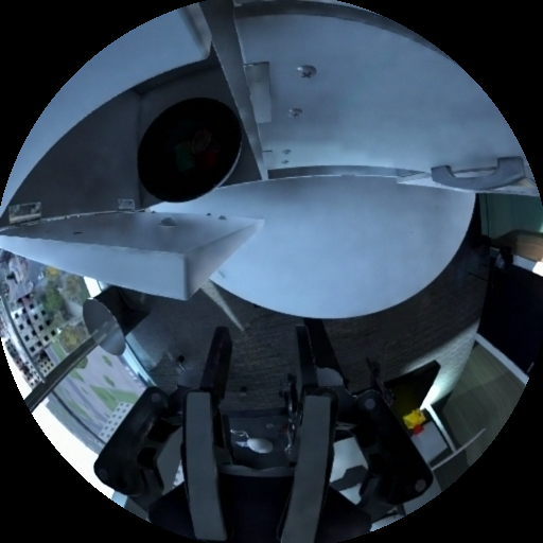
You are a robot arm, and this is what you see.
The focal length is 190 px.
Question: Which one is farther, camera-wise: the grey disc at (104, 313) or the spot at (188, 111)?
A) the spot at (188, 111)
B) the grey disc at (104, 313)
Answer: B

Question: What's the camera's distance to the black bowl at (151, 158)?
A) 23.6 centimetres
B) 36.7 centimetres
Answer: A

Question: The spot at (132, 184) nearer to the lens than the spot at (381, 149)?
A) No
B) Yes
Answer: A

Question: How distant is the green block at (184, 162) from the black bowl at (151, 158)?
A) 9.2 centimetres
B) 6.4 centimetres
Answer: B

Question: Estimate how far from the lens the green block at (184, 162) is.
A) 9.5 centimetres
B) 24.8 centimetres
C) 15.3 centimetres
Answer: B

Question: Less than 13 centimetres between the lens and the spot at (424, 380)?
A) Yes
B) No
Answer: B

